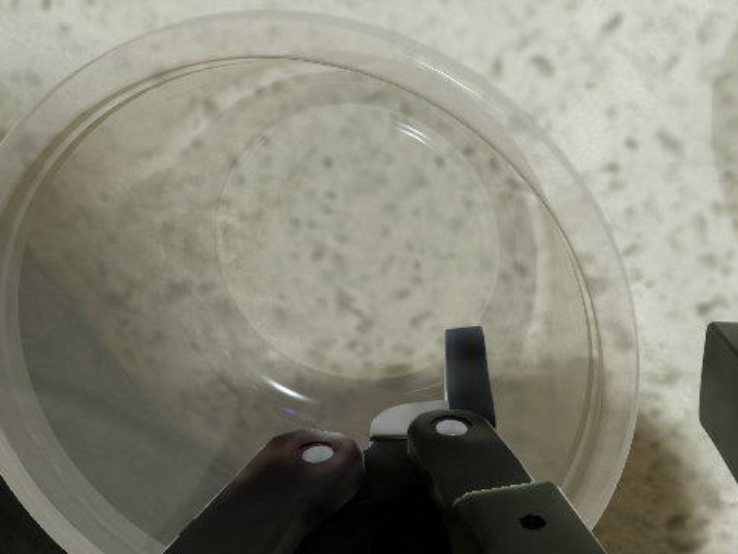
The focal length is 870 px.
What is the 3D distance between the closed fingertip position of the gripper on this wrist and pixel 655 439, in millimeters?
95

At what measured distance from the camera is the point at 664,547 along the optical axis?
0.263 meters

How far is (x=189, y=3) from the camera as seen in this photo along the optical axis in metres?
0.225

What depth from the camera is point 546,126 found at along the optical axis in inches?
8.71

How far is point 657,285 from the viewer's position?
0.761 ft

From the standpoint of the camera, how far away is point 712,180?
0.219 m

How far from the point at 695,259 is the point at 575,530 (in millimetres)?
153

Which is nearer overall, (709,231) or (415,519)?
(415,519)

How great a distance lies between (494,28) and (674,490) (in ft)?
0.474

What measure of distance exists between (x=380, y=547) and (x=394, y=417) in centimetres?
2.2

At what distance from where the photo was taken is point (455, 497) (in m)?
0.107

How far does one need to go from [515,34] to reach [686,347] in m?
0.098

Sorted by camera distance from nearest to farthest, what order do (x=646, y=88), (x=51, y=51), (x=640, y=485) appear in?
(x=646, y=88), (x=51, y=51), (x=640, y=485)

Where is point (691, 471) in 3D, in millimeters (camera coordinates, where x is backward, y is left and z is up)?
(-252, -95, -57)

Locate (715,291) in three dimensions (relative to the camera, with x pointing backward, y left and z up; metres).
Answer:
(-0.230, -0.093, -0.004)

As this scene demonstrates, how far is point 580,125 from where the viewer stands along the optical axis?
0.220m

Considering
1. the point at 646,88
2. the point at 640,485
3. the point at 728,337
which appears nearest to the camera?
the point at 728,337

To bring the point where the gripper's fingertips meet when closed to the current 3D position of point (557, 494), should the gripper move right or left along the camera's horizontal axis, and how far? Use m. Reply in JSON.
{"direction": "left", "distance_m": 0.021}

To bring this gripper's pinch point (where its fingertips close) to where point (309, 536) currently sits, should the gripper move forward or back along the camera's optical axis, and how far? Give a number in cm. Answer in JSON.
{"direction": "back", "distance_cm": 5.2}

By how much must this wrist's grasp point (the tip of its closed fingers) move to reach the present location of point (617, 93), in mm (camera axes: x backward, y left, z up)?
(-46, -19, 63)

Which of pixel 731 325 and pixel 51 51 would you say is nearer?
pixel 731 325

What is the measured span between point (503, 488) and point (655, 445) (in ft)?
0.540

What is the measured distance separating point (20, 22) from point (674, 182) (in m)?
0.176

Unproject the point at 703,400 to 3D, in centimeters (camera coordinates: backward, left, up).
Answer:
(-16.5, -6.4, -2.4)

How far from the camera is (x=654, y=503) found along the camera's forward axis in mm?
258

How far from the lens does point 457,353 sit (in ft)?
0.505

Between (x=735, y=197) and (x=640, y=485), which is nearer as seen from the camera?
(x=735, y=197)
